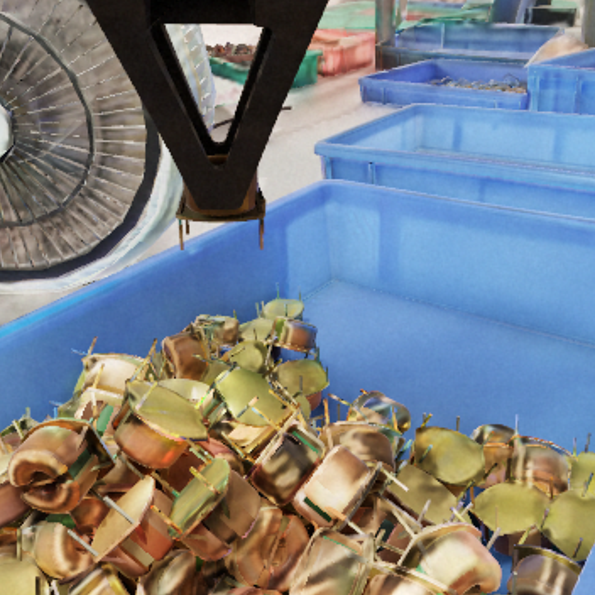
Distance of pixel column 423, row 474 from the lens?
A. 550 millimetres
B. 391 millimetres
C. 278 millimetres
C. 278 millimetres
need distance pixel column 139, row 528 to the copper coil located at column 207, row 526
22 millimetres
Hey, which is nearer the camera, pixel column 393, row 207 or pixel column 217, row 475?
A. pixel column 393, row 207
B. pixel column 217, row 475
B. pixel column 217, row 475
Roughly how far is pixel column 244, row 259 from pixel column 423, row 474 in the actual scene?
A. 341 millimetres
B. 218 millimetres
B. 218 millimetres
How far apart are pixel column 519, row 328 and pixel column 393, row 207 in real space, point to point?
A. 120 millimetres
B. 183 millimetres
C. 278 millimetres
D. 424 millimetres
A. 120 millimetres
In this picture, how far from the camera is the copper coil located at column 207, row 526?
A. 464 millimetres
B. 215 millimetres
B. 215 millimetres
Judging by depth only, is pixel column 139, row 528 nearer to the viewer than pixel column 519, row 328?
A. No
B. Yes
B. Yes
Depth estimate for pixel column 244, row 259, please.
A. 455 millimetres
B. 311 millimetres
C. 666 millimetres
A. 455 millimetres
